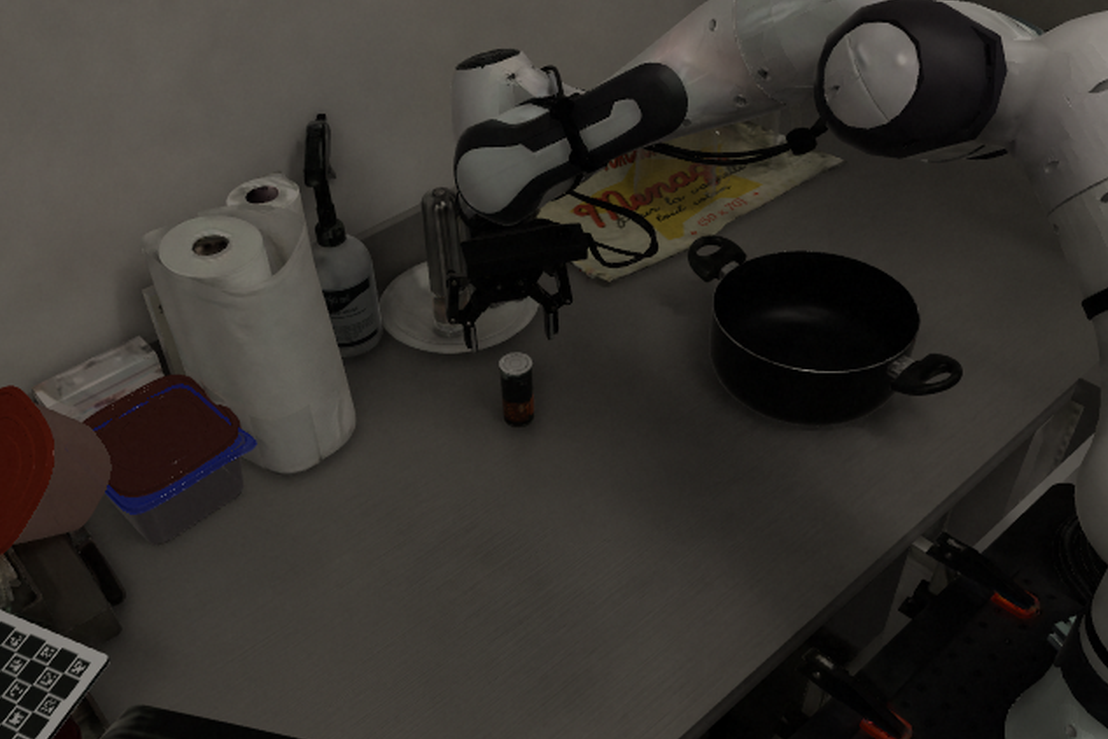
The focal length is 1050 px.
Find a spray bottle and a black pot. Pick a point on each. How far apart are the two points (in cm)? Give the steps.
Spray bottle: at (354, 309), depth: about 138.4 cm
Black pot: at (825, 368), depth: about 134.4 cm
Difference across the image: about 61.5 cm
Depth difference = 138.4 - 134.4 = 4.0 cm
Straight-line distance = sqrt(difference across the image^2 + depth difference^2) = sqrt(61.5^2 + 4.0^2) = 61.6 cm
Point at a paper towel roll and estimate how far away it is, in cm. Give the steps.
Location: (272, 333)
Edges: (213, 208), (305, 469)
Size in the image = sqrt((305 - 213)^2 + (469 - 208)^2) = 277 px
True size: about 32.5 cm
Depth = focal length * true size / size in the image = 1050 * 32.5 / 277 = 123.2 cm
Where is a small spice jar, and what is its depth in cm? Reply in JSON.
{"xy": [522, 401], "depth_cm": 127.7}
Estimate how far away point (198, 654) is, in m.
1.087
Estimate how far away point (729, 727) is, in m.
1.217
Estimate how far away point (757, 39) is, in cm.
80.4
